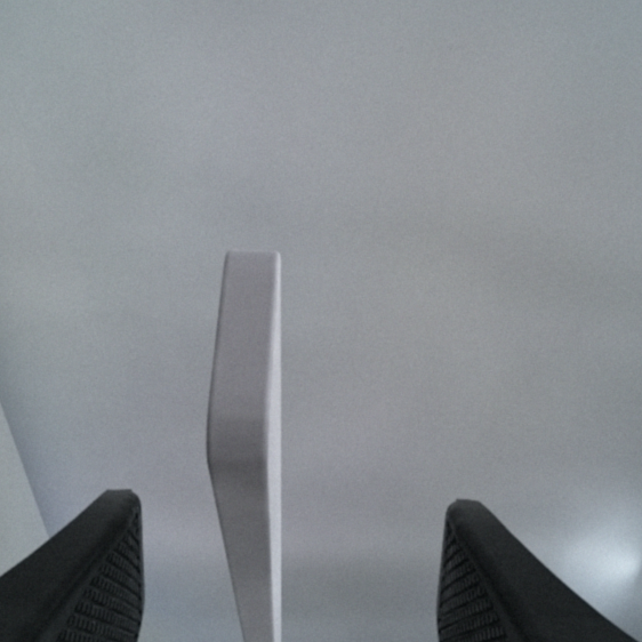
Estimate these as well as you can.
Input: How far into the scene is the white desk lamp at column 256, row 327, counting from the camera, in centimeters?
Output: 10.8
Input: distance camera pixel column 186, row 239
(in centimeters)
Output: 73.8
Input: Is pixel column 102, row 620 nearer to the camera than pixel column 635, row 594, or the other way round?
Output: pixel column 102, row 620
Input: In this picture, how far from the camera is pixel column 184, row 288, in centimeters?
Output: 76.9
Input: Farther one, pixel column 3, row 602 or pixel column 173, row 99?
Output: pixel column 173, row 99
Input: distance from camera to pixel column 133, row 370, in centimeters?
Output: 82.7
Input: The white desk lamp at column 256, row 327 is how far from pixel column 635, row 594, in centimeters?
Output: 110.0
